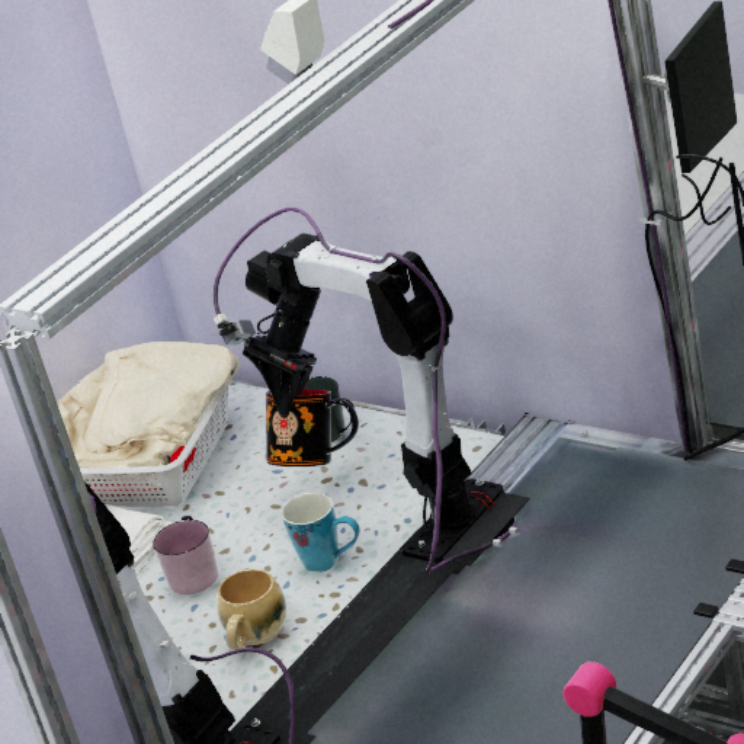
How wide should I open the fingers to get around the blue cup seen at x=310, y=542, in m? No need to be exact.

0.1 m

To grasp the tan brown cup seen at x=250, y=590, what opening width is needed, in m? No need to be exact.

0.1 m

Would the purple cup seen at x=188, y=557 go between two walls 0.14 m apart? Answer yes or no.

Yes

